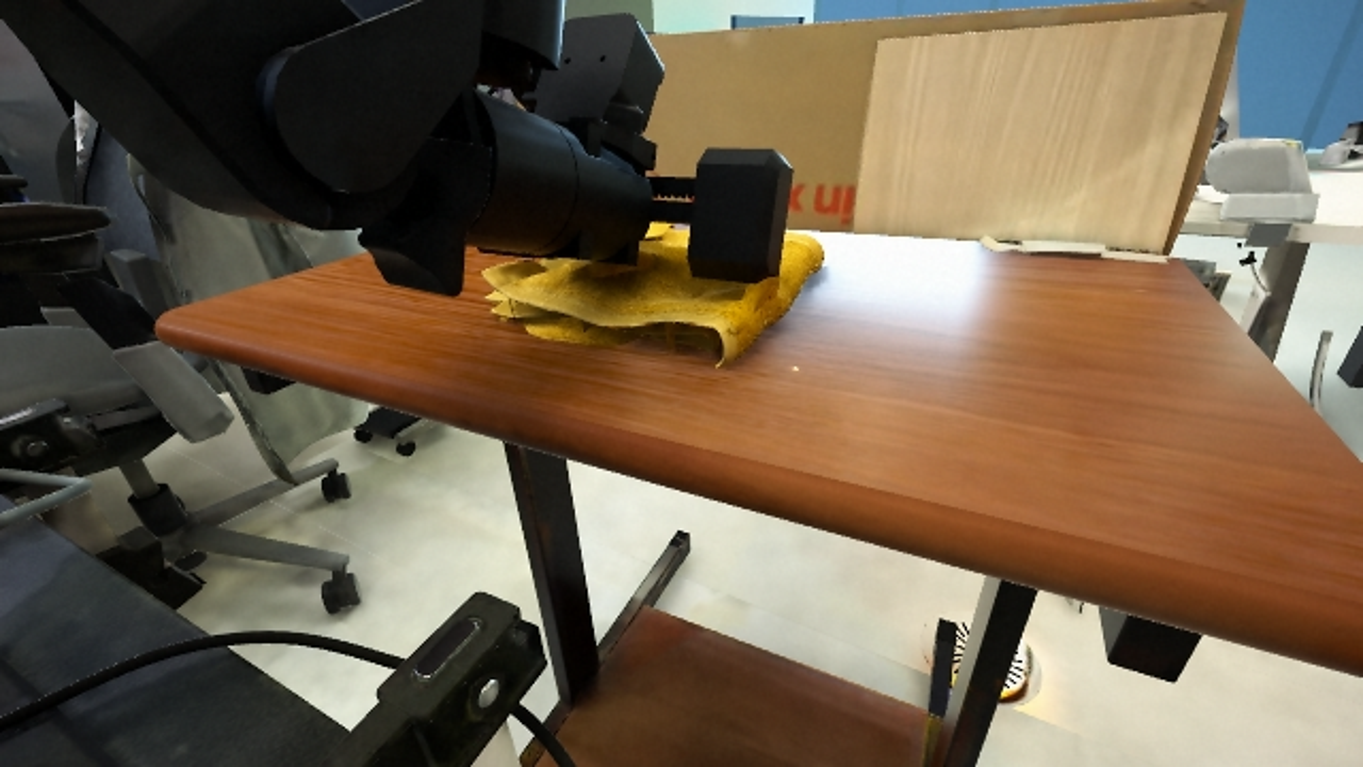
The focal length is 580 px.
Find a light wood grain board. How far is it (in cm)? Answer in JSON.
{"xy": [1129, 131], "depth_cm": 39.7}
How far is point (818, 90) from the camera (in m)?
0.49
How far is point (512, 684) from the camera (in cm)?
15.2
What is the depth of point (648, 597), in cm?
103.3
